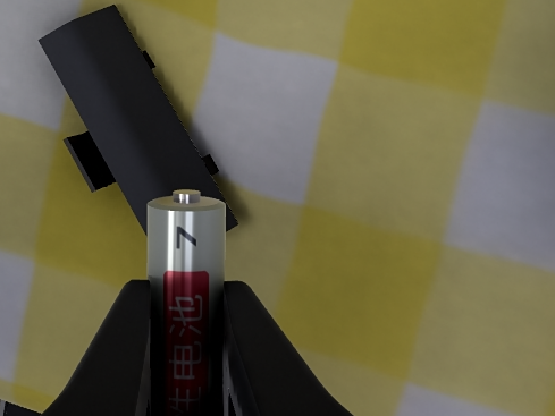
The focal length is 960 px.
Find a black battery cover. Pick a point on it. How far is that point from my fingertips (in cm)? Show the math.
Where the fingertips would meet: at (186, 314), depth ≈ 13.1 cm
Black battery cover: at (126, 116), depth ≈ 20.0 cm
Forward = object depth - fingertip depth = 20.0 - 13.1 = 6.9 cm
Right of the fingertips ≈ -1.0 cm
Down from the fingertips ≈ -2.8 cm
Straight-line distance = sqrt(forward^2 + right^2 + down^2) = sqrt(6.9^2 + (-1.0)^2 + (-2.8)^2) = 7.5 cm
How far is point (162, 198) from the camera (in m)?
0.129
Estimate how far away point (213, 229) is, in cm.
12.3
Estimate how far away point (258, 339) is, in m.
0.107
